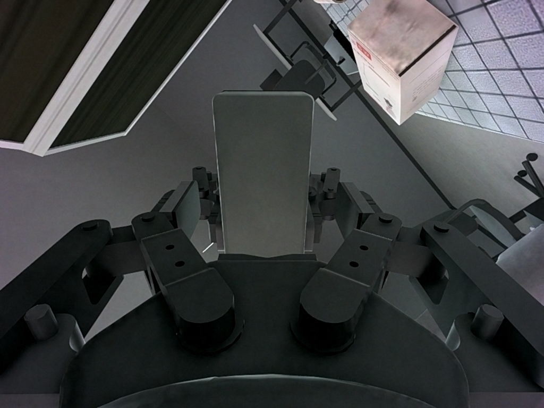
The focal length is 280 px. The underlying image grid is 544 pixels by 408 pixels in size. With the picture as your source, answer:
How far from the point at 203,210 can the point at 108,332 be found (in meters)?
0.154

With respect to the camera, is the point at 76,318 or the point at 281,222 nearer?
the point at 76,318

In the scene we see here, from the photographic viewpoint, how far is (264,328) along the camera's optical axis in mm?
64

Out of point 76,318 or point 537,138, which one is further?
point 537,138

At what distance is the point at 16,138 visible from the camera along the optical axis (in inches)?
38.97

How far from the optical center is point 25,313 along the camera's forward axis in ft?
0.216

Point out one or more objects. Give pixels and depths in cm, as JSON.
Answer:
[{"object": "white lamp box", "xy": [422, 48], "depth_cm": 32.3}, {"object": "whiteboard eraser", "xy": [270, 120], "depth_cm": 13.5}]

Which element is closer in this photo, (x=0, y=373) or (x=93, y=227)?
(x=0, y=373)

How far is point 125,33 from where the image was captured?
90.1 centimetres

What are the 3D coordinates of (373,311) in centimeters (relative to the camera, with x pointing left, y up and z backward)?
(-2.5, -2.6, -6.9)

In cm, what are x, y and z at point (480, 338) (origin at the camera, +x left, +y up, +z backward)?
(-5.1, -3.3, -6.9)

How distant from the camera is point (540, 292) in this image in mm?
405

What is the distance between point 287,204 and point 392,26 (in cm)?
31.1

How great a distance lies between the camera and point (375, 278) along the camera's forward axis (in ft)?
0.239

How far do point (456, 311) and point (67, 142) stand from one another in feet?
4.735

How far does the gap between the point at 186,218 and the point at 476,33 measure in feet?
1.188

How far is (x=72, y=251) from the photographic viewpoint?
3.43 inches

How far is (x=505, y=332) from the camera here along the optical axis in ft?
0.218
